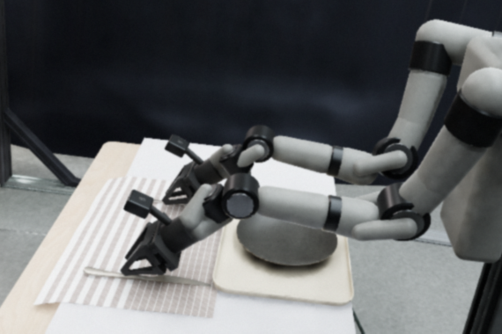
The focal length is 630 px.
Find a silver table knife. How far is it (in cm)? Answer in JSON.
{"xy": [96, 272], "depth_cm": 113.5}
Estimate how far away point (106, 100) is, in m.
2.68
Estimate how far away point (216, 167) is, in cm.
132.4
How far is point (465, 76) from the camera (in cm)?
120.2
